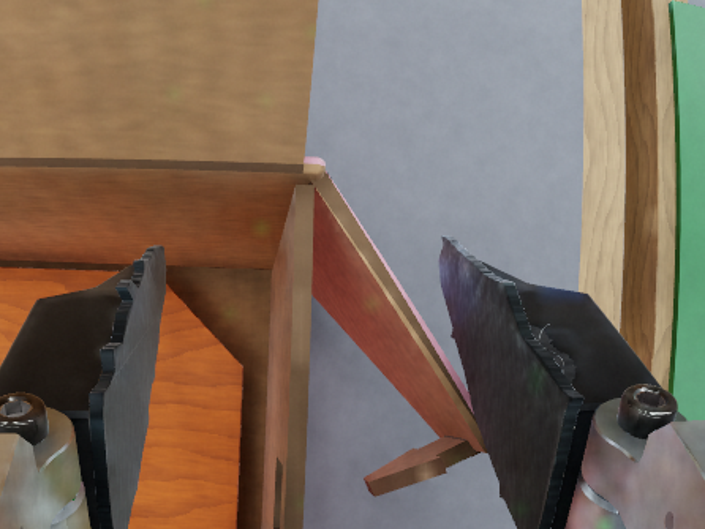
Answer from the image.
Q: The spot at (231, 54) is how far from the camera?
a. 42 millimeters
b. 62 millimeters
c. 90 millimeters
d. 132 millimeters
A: c. 90 millimeters
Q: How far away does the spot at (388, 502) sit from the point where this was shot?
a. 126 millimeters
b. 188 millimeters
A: b. 188 millimeters
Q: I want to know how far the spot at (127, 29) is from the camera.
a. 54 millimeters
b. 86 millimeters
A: b. 86 millimeters
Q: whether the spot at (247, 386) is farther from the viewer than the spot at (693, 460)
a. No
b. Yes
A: b. Yes
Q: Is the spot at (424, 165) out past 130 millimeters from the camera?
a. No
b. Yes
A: b. Yes
